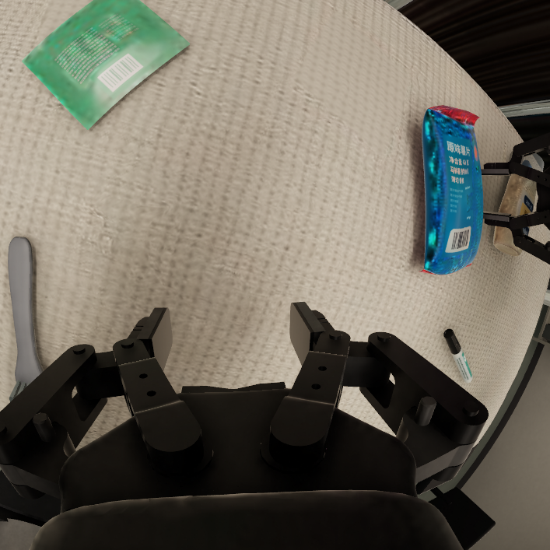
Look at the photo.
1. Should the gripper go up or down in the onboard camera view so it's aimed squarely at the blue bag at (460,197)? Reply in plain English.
It has to go up to point at the blue bag.
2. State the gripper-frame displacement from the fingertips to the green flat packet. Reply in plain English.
Head 7.4 centimeters to the left, 16.4 centimeters up and 5.7 centimeters forward.
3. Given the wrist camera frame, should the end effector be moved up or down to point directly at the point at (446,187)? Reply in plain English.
In the picture, up.
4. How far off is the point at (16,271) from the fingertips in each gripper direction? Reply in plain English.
Shift 15.4 centimeters to the left, 1.6 centimeters up and 3.6 centimeters forward.
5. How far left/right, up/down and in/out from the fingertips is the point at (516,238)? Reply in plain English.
30.0 centimeters to the right, 3.7 centimeters up and 6.6 centimeters forward in the gripper frame.
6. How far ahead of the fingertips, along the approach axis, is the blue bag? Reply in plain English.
About 7.7 centimeters along the axis.
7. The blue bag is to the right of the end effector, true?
yes
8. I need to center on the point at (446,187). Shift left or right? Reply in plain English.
Should be right.
